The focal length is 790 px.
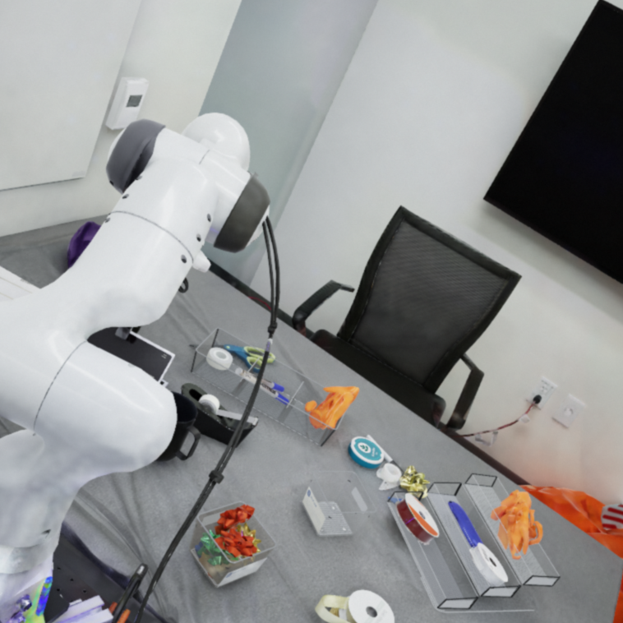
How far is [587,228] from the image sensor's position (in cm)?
267.1

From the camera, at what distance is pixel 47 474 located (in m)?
0.834

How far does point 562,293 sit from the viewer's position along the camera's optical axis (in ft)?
9.461

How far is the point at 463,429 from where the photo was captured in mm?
3195

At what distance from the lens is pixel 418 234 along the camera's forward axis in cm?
256.2

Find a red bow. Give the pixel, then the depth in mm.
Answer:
(225,521), 1244 mm

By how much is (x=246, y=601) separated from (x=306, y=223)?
2.195 m

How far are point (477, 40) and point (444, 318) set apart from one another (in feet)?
3.328

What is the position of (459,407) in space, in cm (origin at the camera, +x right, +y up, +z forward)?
(43.2, -27.9, 231.6)

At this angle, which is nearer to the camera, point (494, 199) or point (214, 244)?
point (214, 244)

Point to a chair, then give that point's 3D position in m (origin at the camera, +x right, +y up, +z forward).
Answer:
(413, 274), at (0.328, 0.121, 2.569)

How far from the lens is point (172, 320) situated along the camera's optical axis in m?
1.812

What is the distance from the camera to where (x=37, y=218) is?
1.871 m

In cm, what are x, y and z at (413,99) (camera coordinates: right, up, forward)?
(37.7, 78.6, 294.9)

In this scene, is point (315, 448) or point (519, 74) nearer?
point (315, 448)

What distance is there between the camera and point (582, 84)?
254.9cm

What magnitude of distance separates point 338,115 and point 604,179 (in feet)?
3.420

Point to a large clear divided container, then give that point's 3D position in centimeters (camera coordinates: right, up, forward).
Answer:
(468, 596), at (28.5, -51.8, 144.7)

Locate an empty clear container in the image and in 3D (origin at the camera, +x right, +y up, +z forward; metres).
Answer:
(331, 502), at (0.038, -0.364, 1.515)

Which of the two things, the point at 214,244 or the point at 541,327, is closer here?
the point at 214,244

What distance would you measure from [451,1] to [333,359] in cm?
152.8
